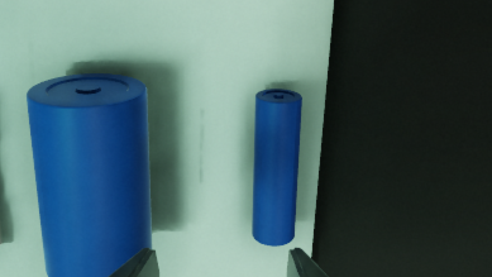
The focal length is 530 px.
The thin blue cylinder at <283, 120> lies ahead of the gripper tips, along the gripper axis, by 4.6 cm.
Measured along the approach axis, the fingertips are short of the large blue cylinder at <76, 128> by 3.0 cm.
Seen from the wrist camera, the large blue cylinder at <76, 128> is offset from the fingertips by 3.8 cm left.
